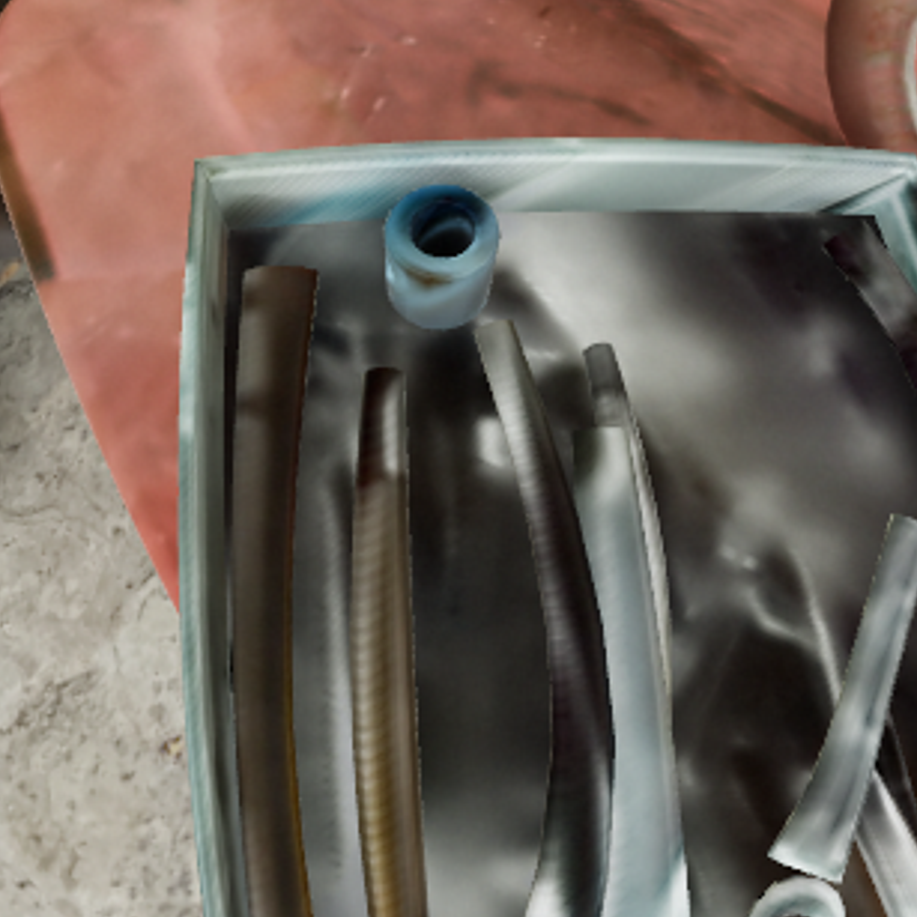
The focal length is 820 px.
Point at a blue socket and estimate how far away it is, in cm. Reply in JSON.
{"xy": [443, 276], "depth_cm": 12.7}
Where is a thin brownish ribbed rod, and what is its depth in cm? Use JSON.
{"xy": [383, 804], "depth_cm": 10.1}
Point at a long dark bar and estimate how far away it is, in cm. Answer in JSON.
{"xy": [264, 802], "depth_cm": 10.4}
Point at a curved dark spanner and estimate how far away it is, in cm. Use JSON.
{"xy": [574, 643], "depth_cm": 10.7}
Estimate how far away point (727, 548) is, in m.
0.14
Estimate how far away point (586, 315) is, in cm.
14.8
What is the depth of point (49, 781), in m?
0.69
